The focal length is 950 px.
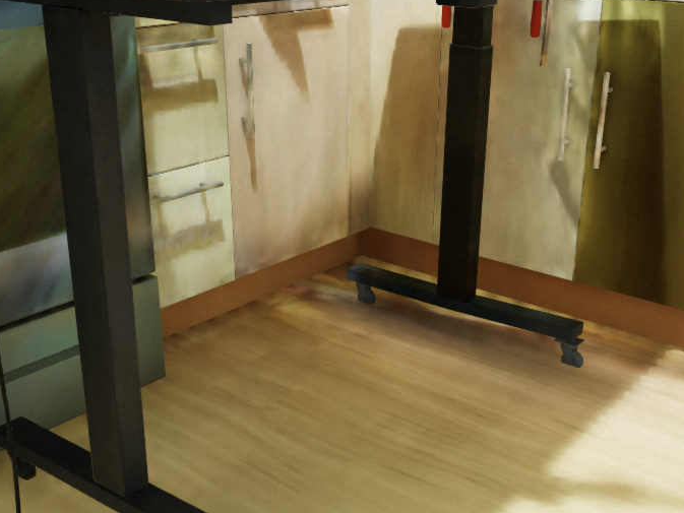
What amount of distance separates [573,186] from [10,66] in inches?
48.05

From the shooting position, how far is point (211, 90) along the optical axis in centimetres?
203.6

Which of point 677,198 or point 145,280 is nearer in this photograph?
point 145,280

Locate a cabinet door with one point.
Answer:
(678, 63)

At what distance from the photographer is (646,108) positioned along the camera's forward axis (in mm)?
1985

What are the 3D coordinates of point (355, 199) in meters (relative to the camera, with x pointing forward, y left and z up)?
(2.503, -0.035, 0.149)

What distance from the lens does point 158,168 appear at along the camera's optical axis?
1968mm

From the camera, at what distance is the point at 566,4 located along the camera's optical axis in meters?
2.04

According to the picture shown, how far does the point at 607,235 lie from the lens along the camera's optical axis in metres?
2.12

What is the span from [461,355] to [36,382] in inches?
35.70

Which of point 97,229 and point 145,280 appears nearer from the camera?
point 97,229

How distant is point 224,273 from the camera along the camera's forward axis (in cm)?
218.2

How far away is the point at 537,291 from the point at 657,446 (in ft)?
2.22

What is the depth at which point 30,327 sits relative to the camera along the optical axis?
1676 mm

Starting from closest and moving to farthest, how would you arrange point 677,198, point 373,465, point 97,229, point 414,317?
point 97,229
point 373,465
point 677,198
point 414,317

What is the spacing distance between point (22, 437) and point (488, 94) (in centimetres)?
115.4

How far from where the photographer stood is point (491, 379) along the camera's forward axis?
1990 mm

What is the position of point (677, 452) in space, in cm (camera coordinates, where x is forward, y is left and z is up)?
(171.7, -62.0, -36.2)
